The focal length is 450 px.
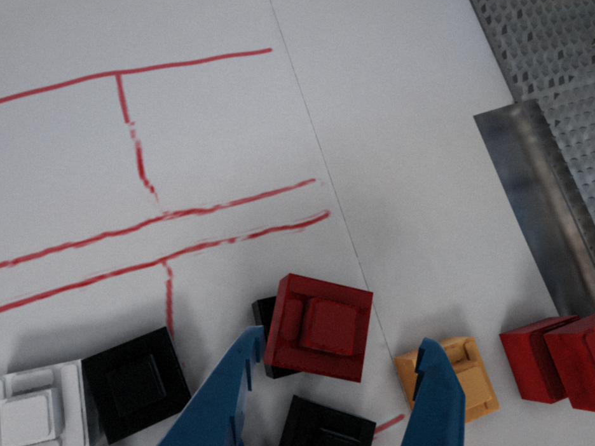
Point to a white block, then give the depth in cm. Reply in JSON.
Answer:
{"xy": [28, 401], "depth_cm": 15.0}

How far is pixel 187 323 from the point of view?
0.646 ft

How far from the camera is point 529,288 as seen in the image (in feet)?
0.781

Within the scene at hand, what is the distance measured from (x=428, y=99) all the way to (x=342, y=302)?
14.7cm

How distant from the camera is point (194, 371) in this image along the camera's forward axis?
192 mm

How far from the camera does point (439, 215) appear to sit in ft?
0.779

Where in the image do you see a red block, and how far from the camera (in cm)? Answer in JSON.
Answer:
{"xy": [300, 336], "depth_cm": 15.5}

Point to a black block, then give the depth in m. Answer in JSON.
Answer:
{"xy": [121, 384], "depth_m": 0.157}

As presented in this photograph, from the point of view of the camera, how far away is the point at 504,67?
268mm

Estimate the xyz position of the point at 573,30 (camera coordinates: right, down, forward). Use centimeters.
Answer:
(17.5, -12.2, 29.0)

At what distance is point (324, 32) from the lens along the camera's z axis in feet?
0.824

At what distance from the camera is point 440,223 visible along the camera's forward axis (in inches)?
9.31

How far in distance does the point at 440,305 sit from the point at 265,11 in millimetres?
180

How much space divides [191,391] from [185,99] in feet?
0.446

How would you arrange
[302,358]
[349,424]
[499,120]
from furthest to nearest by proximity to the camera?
[499,120] → [349,424] → [302,358]

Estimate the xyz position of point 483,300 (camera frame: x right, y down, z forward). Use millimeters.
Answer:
(94, 39, 231)

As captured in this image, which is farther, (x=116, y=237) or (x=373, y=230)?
(x=373, y=230)

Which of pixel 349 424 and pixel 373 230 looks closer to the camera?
pixel 349 424

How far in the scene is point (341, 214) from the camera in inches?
8.88
